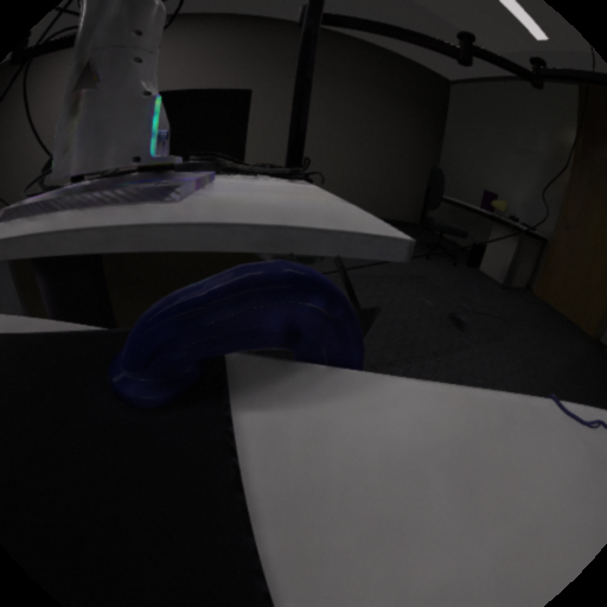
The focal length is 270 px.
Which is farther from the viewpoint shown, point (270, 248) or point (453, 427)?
point (270, 248)

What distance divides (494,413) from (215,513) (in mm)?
90

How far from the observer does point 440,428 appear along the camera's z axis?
0.217 feet

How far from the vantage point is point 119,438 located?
0.05 meters

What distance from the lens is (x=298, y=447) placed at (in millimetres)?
59

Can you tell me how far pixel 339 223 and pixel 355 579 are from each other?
188mm

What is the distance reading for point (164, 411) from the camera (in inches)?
2.34

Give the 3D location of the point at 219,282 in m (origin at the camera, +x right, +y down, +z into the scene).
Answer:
(-0.022, -0.006, 0.069)

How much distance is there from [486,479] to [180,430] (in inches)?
3.25

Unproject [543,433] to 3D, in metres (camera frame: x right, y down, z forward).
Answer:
(0.087, 0.047, 0.060)

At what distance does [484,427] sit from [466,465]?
0.02 meters

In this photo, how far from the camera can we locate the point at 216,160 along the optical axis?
453 mm

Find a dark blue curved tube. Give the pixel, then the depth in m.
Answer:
(240, 314), 0.074 m

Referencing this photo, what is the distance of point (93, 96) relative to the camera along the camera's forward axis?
0.472ft

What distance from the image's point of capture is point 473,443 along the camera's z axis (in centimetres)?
6.1

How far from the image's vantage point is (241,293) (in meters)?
0.07

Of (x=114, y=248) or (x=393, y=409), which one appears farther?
(x=114, y=248)

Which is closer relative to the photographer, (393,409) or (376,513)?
(376,513)
